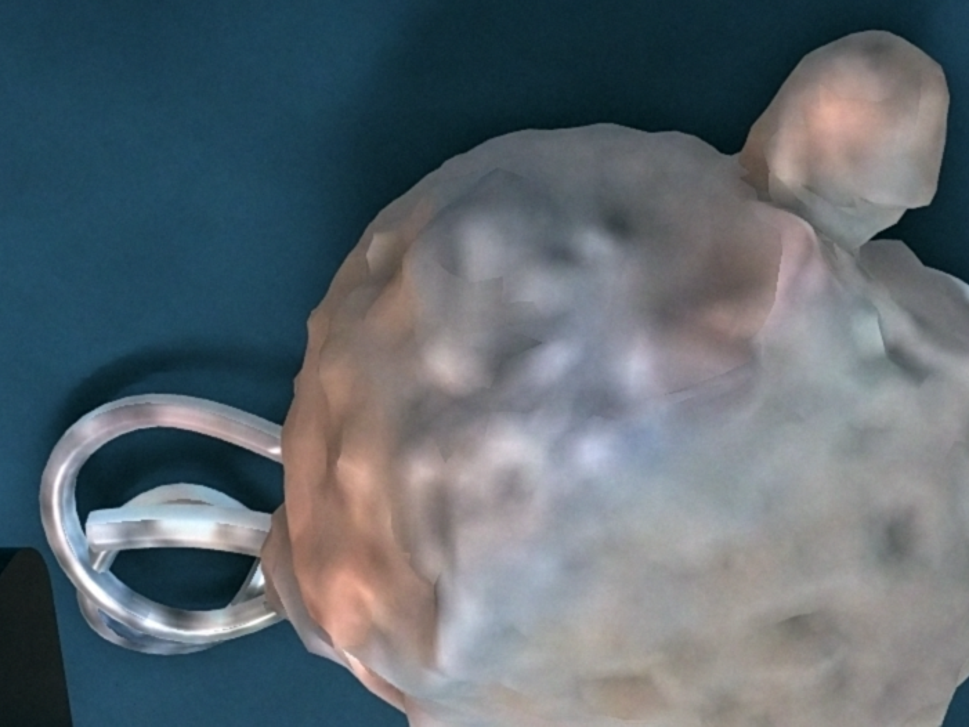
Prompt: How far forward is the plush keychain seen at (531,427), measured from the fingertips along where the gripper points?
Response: 1.0 cm along the approach axis.

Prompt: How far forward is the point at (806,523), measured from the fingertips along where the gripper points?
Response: 1.6 cm along the approach axis.

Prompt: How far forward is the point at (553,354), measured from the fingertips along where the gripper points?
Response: 1.4 cm along the approach axis.

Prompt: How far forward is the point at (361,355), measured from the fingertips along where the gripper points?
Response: 2.1 cm along the approach axis.

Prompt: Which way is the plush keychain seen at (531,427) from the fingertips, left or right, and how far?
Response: Should be 1.3 cm left.

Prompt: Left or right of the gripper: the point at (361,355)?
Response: Left, I think.

